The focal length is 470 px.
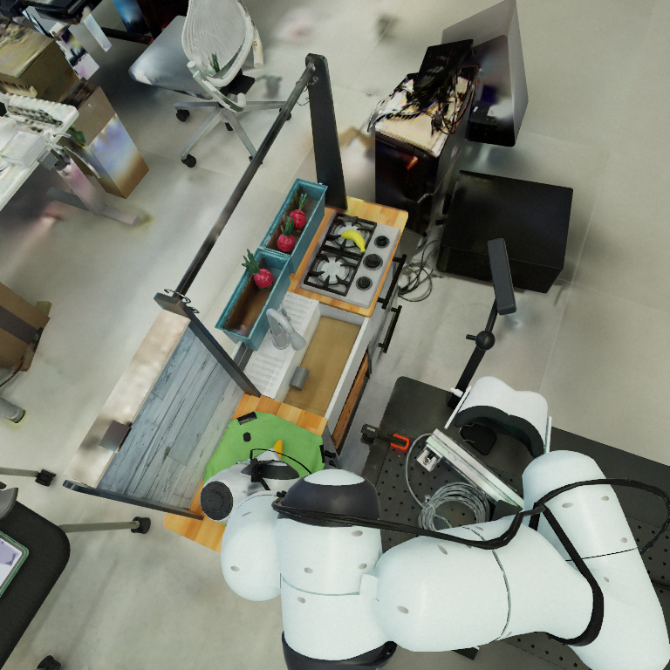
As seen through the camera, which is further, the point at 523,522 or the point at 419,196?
the point at 419,196

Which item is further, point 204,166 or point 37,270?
point 204,166

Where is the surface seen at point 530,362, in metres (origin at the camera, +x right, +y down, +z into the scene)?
(0.778, 0.109, 1.848)

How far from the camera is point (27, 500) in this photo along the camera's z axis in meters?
1.789

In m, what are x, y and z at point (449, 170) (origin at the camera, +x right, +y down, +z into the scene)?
(0.520, -0.746, 2.109)

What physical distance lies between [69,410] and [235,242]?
3.349 feet

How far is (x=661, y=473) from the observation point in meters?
0.985

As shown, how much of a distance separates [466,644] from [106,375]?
1.898 m

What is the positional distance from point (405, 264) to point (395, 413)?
113.0 centimetres

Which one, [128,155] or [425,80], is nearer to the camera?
[425,80]

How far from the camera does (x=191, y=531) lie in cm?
114.5

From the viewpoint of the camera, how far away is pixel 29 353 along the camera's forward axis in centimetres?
203.2

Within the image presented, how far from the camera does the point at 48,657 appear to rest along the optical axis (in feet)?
5.013

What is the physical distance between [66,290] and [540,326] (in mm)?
2131

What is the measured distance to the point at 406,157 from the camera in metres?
1.804

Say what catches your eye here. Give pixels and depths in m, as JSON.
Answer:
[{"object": "black box", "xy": [523, 209], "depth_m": 1.929}, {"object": "work chair", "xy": [222, 44], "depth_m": 1.951}]

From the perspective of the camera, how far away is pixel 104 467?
2.481 ft

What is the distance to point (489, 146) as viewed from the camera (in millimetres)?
2340
